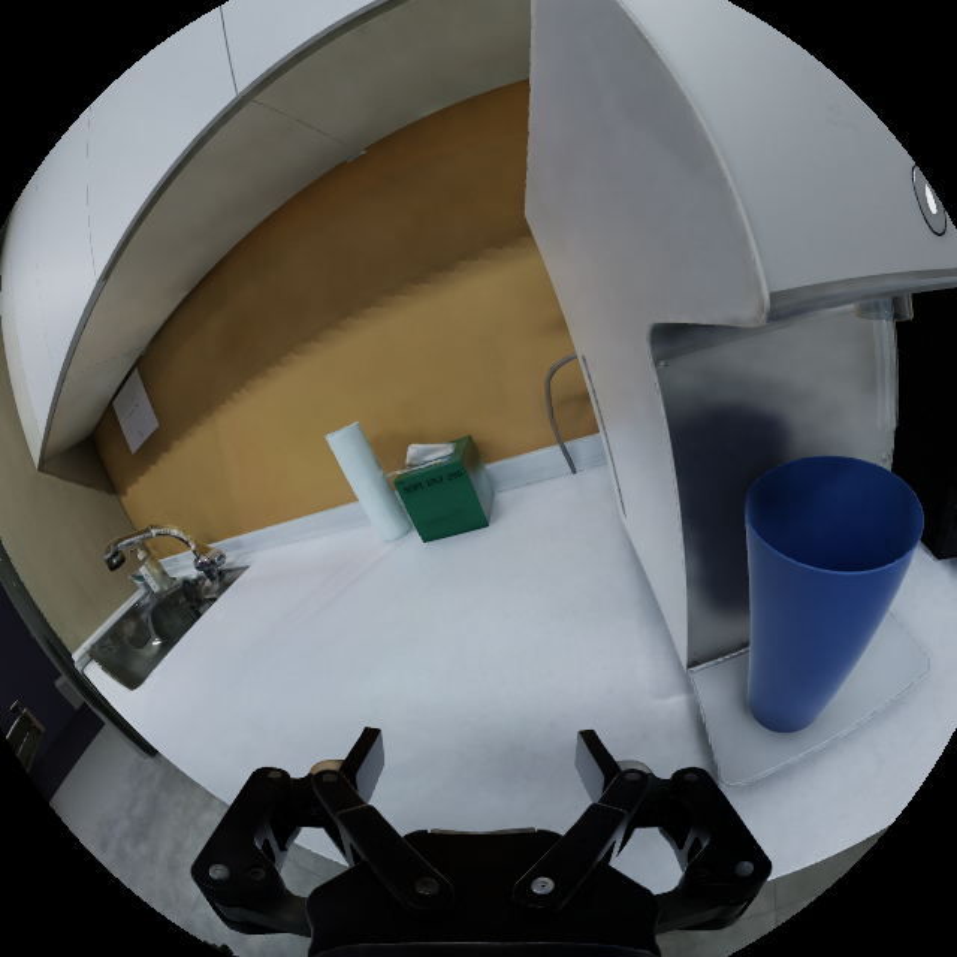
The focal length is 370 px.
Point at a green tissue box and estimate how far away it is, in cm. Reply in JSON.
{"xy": [468, 495], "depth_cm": 54.7}
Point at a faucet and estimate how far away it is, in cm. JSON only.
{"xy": [210, 564], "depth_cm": 80.9}
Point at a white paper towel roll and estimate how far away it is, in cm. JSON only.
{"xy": [365, 461], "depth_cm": 59.4}
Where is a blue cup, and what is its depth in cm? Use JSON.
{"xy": [803, 607], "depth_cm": 9.4}
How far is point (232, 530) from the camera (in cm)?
93.8
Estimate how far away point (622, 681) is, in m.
0.250
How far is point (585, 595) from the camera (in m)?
0.357
